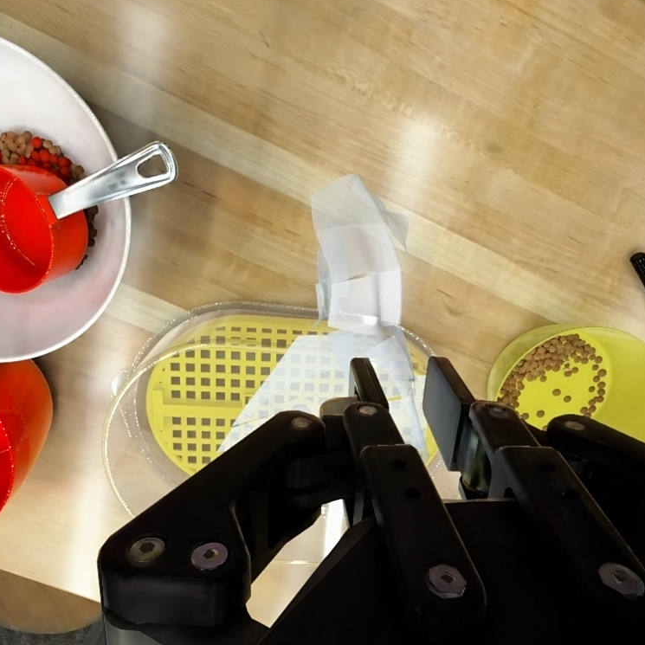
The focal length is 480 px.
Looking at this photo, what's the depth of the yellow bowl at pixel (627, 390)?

approximately 35.3 cm

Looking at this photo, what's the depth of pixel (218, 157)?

approximately 32.0 cm

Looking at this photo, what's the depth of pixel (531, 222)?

approximately 33.5 cm

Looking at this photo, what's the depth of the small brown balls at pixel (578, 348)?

approximately 35.5 cm

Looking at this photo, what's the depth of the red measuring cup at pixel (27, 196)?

approximately 29.8 cm

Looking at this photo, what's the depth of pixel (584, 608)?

approximately 6.9 cm

